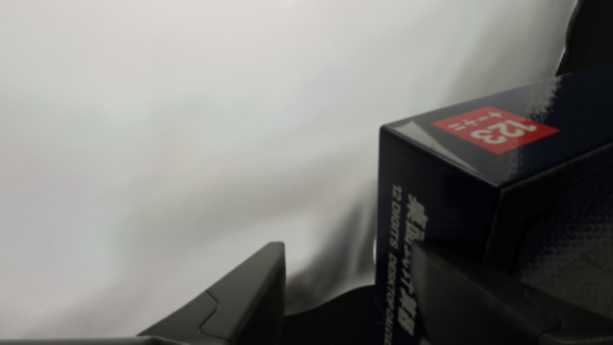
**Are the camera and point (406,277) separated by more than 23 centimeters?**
no

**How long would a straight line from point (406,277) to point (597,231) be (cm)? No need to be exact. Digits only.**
6

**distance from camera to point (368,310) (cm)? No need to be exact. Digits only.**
31

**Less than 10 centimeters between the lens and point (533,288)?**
yes

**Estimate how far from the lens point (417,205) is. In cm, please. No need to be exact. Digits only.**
10

